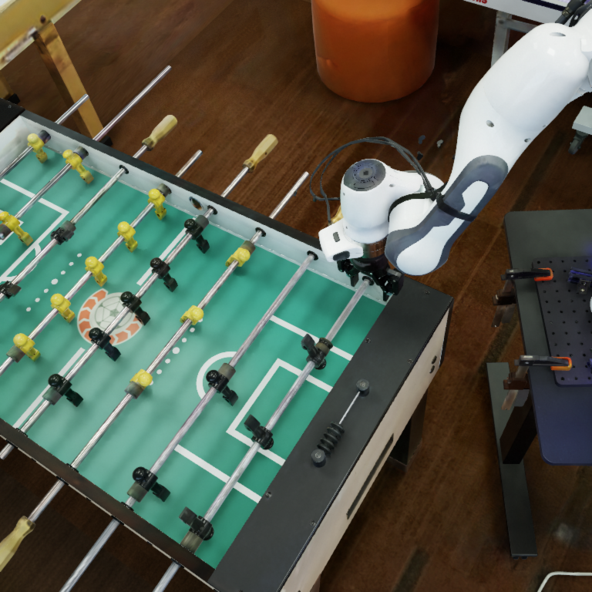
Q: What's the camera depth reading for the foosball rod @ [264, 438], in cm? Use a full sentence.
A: The depth of the foosball rod @ [264, 438] is 132 cm.
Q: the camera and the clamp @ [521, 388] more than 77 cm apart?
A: yep
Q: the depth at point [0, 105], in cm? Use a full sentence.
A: From where the picture was taken, point [0, 105] is about 192 cm away.
